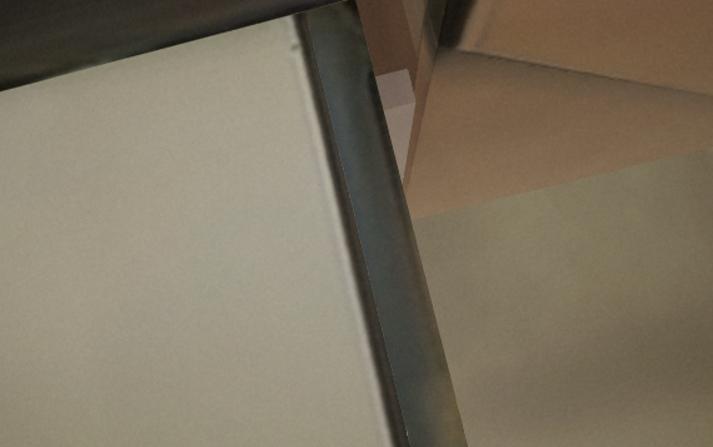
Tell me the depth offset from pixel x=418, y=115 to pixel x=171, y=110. -6.6 cm
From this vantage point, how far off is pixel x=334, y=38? 23.0 cm
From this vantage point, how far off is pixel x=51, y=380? 29.7 cm
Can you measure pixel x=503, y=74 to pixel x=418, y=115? 6.9 cm
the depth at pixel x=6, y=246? 30.5 cm
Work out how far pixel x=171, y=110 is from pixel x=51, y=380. 13.6 cm
